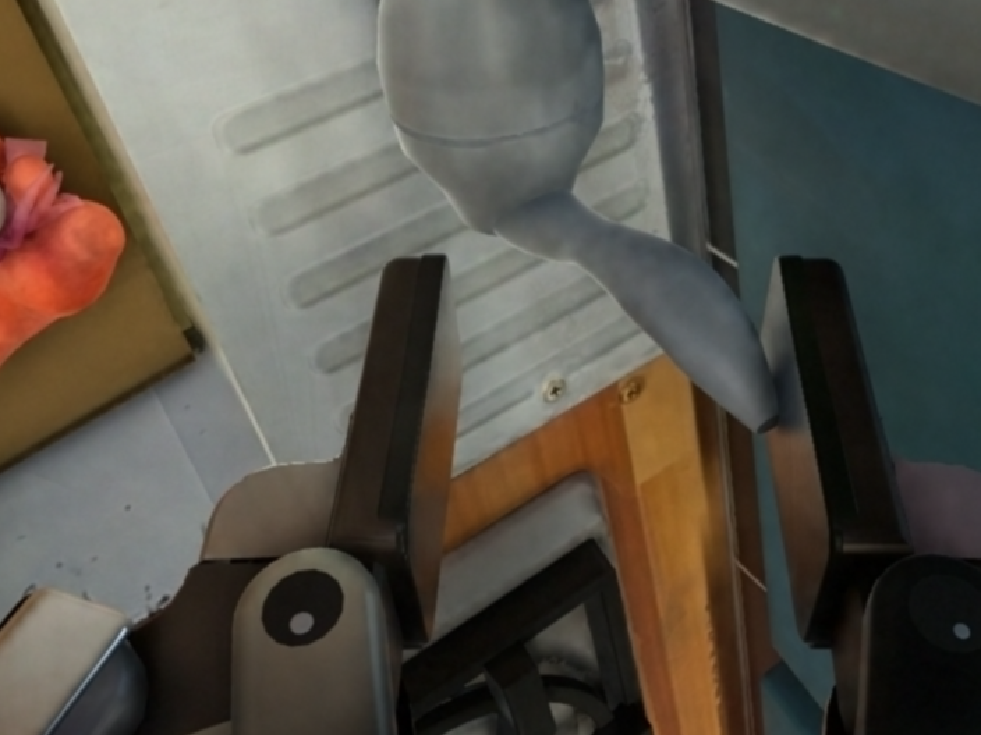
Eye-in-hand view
approach-axis distance from fingertips to the gray faucet lever at x=467, y=43 = 1.1 inches
the pink plush bunny toy at x=6, y=215 side relative to gripper (left/right) = left
left or right from the fingertips to the gray faucet lever at x=467, y=43 = left
fingertip-to-spot at x=435, y=173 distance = 1.5 inches
the spot at x=495, y=485 lateral side relative to the gripper = left
the pink plush bunny toy at x=6, y=215 depth estimate = 9.1 inches
fingers to the spot at x=495, y=485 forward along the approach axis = 2.4 inches
